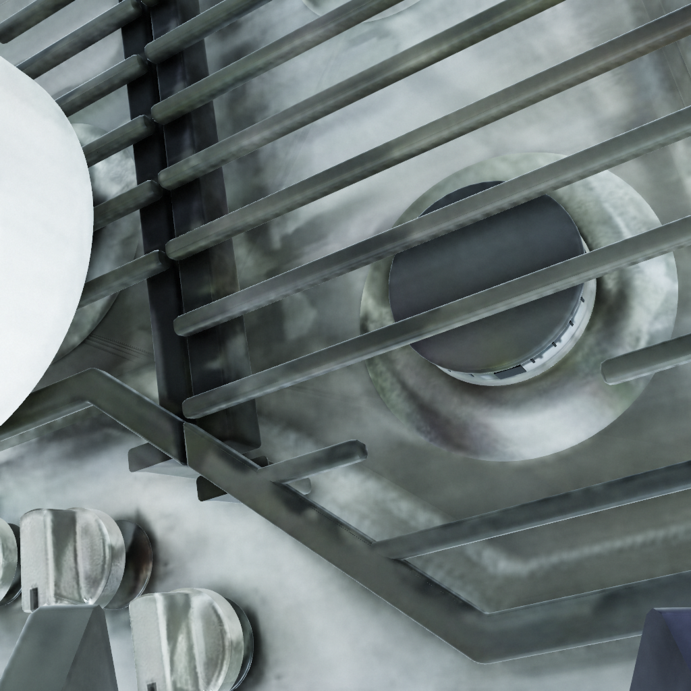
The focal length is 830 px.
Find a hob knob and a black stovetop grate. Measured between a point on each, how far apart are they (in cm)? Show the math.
Hob knob: at (95, 558), depth ~ 33.2 cm
Black stovetop grate: at (216, 440), depth ~ 30.7 cm
Offset in the image plane ~ 7.2 cm
Depth offset = 33.2 - 30.7 = 2.5 cm
Total distance = sqrt(offset in the image plane**2 + depth offset**2) = sqrt(7.2**2 + 2.5**2) = 7.6 cm
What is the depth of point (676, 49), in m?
0.32
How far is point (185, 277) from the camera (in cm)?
34.3
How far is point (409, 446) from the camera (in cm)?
33.6
